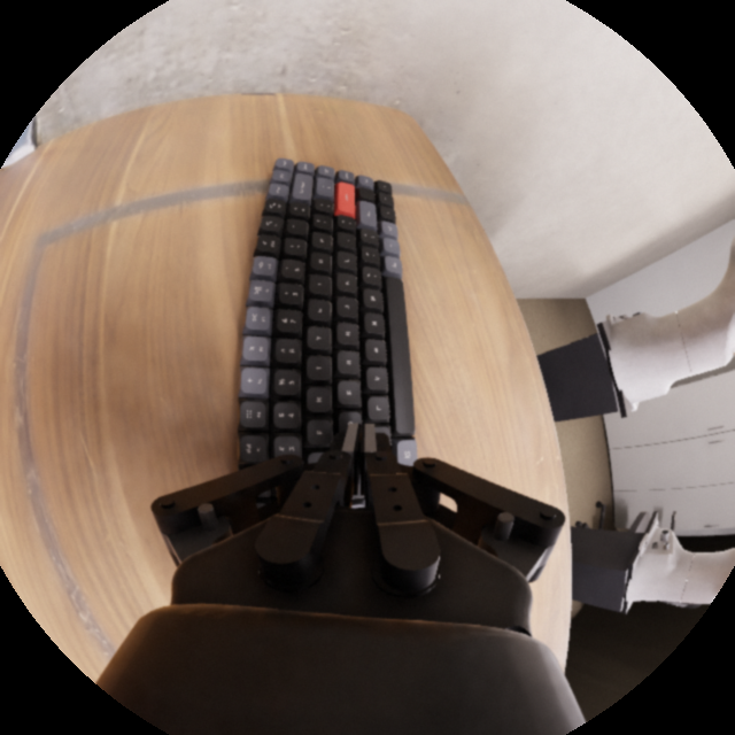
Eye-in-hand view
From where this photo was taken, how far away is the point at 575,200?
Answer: around 25.4 inches
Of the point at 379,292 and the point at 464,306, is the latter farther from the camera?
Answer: yes
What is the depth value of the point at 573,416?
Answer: around 17.5 inches
